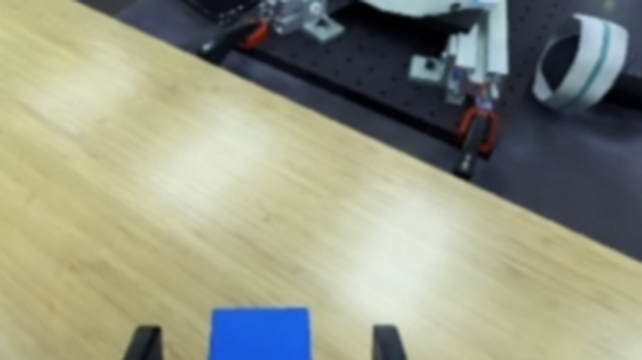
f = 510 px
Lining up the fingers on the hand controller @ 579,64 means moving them ten inches to the right and three inches up.
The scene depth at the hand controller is seventeen inches.
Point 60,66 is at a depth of eighteen inches.
